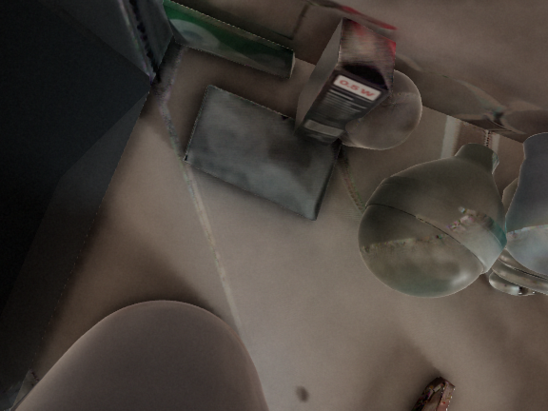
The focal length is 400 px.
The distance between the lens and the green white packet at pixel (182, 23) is 25 centimeters.
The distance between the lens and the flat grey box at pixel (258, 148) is 28 centimeters.
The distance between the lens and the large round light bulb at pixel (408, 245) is 24 centimeters.
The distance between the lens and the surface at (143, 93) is 26 centimeters.
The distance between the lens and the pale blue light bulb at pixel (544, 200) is 25 centimeters.
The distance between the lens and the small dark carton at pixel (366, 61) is 21 centimeters.
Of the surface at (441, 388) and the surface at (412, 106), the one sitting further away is the surface at (441, 388).
